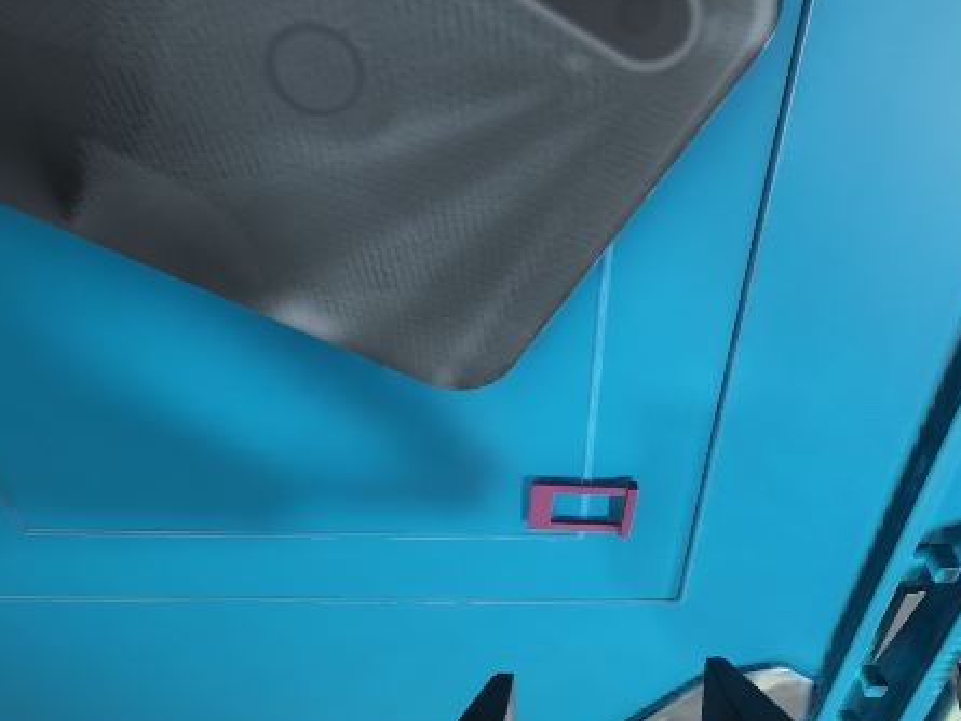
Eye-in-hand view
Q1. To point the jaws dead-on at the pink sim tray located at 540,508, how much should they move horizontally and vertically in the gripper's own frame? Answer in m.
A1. 0.011 meters to the left, then 0.016 meters up

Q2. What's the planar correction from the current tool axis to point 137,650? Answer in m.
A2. 0.098 meters to the left, then 0.027 meters down

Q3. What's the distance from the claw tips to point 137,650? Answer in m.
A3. 0.112 meters

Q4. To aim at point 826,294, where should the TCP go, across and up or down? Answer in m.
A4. 0.032 meters to the right, then 0.059 meters up

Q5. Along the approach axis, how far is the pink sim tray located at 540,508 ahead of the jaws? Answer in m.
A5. 0.031 meters

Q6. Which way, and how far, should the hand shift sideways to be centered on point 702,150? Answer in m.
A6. 0.012 meters to the right

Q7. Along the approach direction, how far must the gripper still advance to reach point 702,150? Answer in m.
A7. 0.009 meters

